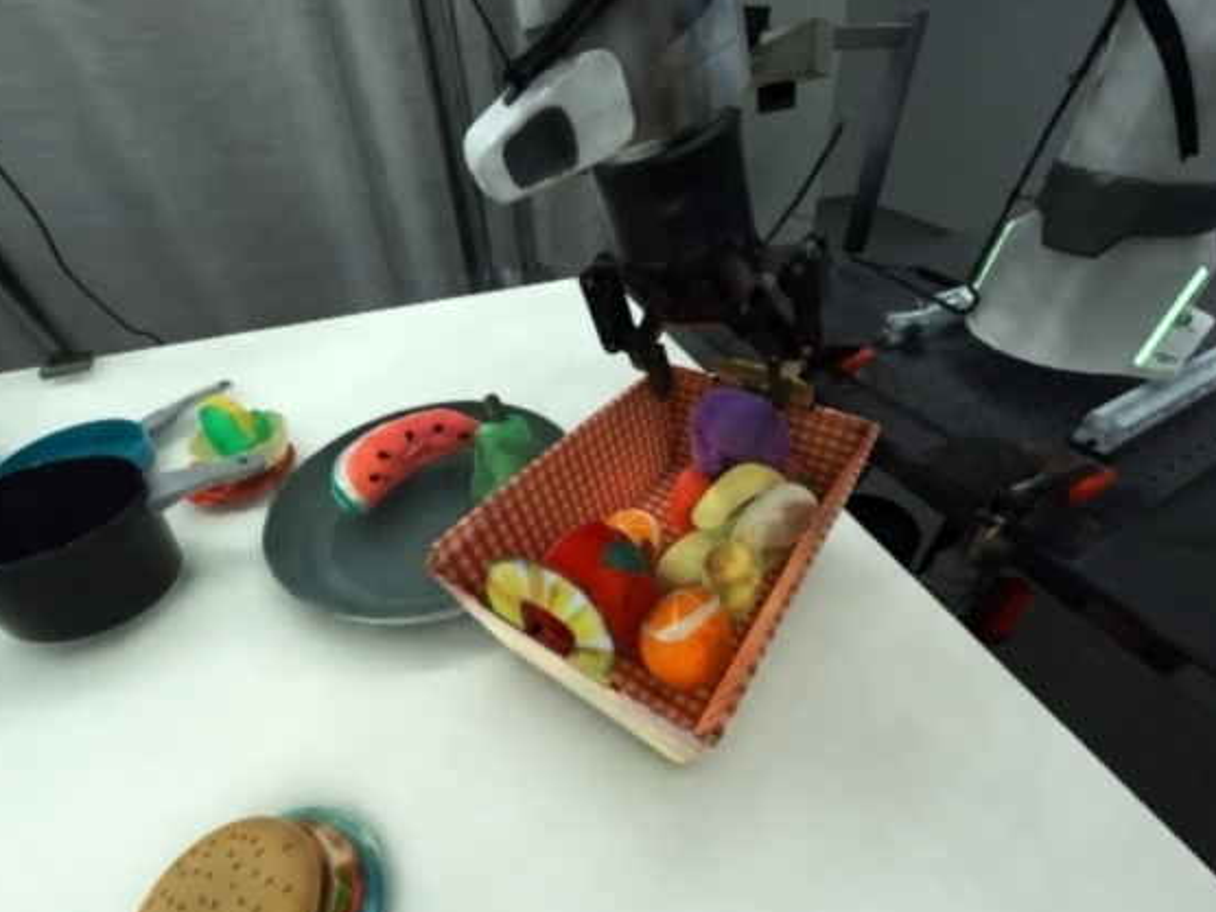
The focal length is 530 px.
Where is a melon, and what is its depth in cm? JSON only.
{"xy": [361, 462], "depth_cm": 41.0}
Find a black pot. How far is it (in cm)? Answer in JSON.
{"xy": [86, 517], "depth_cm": 41.5}
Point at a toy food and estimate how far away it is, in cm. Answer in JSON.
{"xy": [316, 843], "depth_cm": 24.2}
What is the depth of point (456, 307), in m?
0.787
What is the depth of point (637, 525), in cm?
37.8
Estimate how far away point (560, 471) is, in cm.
36.6
